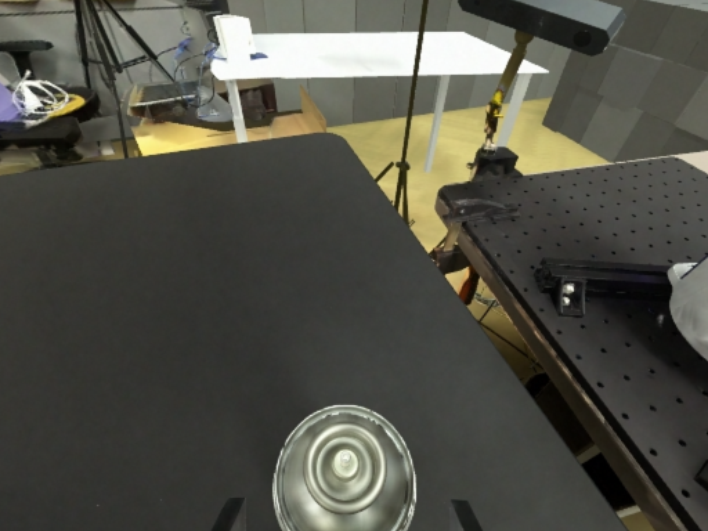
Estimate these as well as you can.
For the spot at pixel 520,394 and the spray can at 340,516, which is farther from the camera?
the spot at pixel 520,394

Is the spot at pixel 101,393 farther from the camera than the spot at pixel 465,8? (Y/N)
N

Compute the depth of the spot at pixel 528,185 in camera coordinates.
570 millimeters

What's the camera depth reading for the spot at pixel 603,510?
279 millimeters

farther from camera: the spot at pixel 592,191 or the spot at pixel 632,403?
the spot at pixel 592,191

